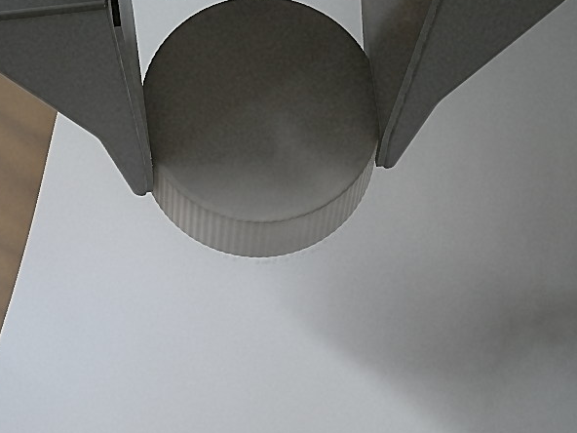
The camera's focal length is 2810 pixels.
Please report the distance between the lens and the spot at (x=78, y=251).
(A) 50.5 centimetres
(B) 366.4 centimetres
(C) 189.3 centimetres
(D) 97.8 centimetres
(A) 50.5 centimetres
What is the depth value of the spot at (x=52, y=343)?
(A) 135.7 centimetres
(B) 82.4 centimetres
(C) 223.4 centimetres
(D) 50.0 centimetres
(D) 50.0 centimetres
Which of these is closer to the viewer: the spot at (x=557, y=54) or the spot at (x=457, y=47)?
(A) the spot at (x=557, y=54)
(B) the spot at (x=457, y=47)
(B) the spot at (x=457, y=47)
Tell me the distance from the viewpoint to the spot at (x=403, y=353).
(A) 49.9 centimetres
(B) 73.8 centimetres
(A) 49.9 centimetres
